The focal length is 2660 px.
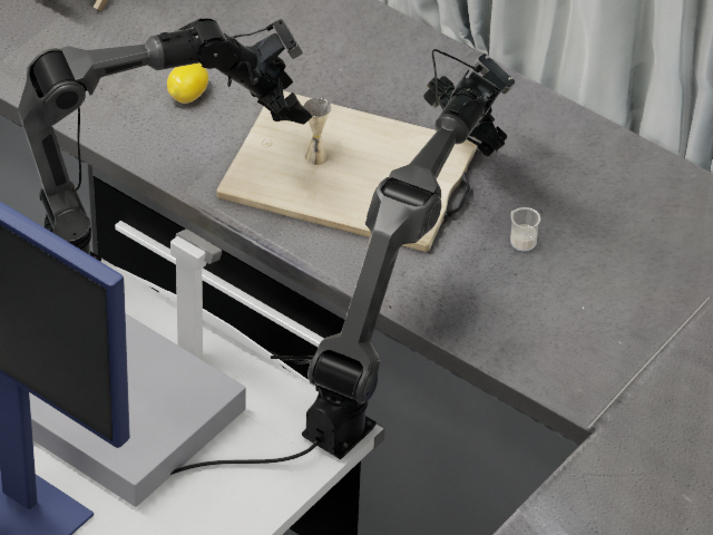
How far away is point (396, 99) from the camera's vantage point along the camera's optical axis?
466.6 centimetres

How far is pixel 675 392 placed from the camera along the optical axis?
4.20 m

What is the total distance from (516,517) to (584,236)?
2.040 ft

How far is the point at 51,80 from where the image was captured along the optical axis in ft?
13.65

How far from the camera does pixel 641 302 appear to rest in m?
4.33

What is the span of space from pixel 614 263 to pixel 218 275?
687mm

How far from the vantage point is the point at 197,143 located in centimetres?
457.3

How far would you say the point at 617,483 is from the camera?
4.06m

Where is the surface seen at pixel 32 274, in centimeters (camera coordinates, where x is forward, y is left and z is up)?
(364.3, 44.4, -1.0)

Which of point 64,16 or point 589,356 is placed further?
point 64,16

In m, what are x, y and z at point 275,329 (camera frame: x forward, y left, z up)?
(4.558, 0.139, -0.106)

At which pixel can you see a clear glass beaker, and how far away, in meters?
[519, 239], 4.387 meters

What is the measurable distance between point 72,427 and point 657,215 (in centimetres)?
105.9

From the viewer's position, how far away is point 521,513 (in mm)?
4017

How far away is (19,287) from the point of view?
368.5cm

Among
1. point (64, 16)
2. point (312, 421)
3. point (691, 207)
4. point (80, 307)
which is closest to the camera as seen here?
point (80, 307)

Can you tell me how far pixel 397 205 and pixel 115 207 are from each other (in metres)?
0.72

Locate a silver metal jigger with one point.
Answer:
(316, 148)

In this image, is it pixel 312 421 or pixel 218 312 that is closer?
pixel 312 421
